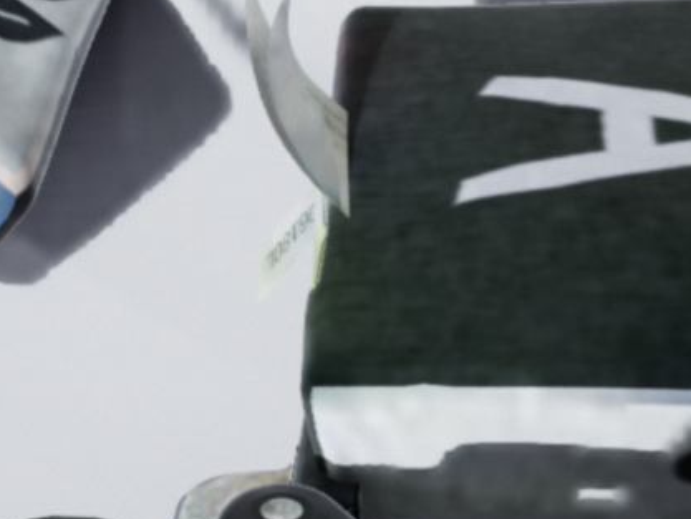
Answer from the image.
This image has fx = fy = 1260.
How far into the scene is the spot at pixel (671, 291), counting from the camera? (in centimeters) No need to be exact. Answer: 12 cm
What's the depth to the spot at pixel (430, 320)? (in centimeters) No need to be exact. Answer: 12 cm
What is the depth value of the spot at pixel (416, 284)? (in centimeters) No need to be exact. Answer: 13 cm
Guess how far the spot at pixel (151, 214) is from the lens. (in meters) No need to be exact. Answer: 0.29 m
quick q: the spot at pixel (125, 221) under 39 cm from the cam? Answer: yes
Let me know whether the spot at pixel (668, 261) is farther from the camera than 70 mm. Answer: yes
